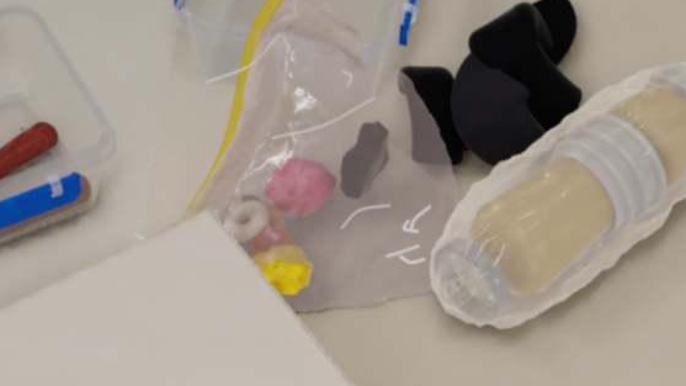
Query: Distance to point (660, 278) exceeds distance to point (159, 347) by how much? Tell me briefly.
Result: Something like 0.27 m.
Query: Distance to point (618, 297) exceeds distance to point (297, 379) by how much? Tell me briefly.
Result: Something like 0.27 m.
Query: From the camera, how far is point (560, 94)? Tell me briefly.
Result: 1.62 m, roughly.
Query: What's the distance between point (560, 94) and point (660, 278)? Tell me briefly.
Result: approx 0.13 m
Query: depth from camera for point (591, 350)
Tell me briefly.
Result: The camera is 1.55 m from point (591, 350).
